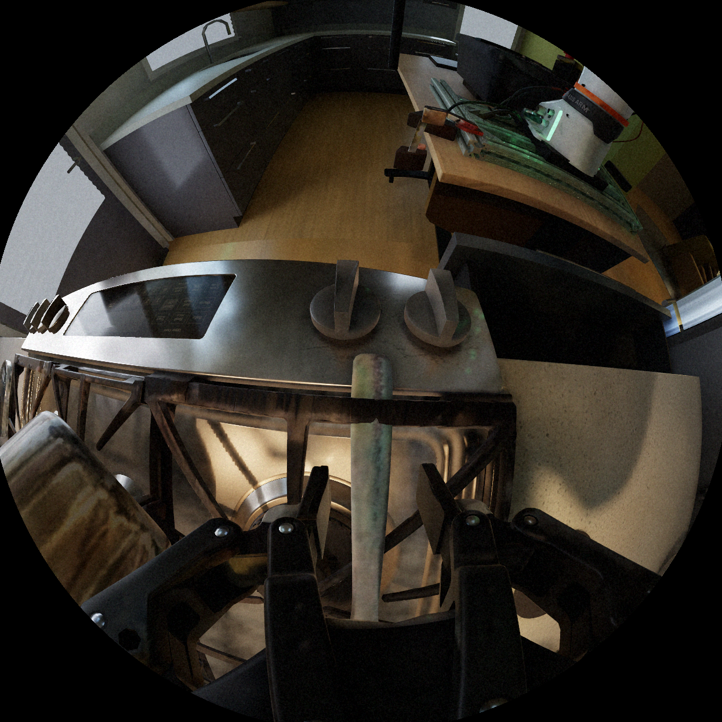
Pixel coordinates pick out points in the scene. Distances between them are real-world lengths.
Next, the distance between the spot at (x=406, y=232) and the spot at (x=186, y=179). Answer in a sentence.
The distance separating the spot at (x=406, y=232) and the spot at (x=186, y=179) is roughly 124.3 centimeters.

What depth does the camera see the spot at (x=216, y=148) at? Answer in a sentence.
The z-distance from the camera to the spot at (x=216, y=148) is 76.5 centimeters.

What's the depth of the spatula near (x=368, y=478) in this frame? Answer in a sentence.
The spatula near (x=368, y=478) has a depth from the camera of 13.4 centimeters.

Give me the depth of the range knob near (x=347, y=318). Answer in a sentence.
The range knob near (x=347, y=318) appears at a camera distance of 15.6 centimeters.

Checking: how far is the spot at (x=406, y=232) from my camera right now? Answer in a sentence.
The estimated depth of the spot at (x=406, y=232) from the camera is 129.4 centimeters.

